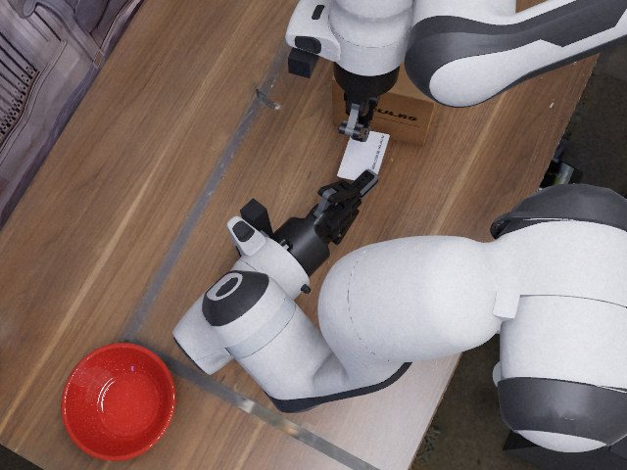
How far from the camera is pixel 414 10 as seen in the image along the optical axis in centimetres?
73.7

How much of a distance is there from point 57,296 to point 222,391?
304mm

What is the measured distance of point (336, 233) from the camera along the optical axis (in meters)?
1.054

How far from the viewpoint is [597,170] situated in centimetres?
213.7

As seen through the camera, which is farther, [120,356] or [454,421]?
[454,421]

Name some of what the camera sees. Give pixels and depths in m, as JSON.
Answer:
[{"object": "red bowl", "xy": [130, 382], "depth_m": 1.177}]

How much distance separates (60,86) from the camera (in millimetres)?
1248

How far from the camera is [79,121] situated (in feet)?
4.290

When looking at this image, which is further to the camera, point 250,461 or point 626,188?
point 626,188

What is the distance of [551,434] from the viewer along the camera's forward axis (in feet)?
1.941

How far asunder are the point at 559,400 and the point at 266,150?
0.783 metres

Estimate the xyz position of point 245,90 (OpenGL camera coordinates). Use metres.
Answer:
(-0.113, 0.240, -1.305)

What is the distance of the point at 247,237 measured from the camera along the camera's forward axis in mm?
1012

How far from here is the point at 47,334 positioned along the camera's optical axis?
1207 millimetres

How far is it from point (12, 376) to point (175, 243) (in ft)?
1.042

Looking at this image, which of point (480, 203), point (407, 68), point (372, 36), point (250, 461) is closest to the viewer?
point (407, 68)

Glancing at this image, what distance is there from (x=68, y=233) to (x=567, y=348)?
0.888 metres

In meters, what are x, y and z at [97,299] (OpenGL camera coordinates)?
(-0.336, -0.100, -1.219)
